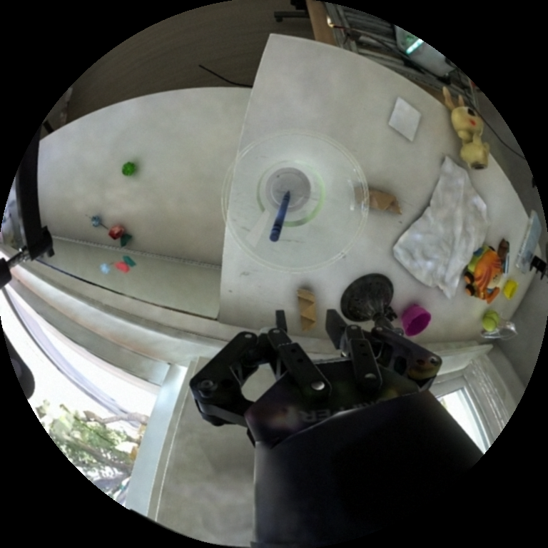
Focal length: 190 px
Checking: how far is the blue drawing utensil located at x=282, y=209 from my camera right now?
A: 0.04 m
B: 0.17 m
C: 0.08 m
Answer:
B: 0.17 m
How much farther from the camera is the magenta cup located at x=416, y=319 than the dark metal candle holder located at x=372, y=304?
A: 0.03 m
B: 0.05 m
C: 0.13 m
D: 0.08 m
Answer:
B: 0.05 m
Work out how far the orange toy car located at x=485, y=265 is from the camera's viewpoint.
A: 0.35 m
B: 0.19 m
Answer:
B: 0.19 m
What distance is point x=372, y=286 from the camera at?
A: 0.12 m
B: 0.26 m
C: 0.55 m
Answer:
B: 0.26 m
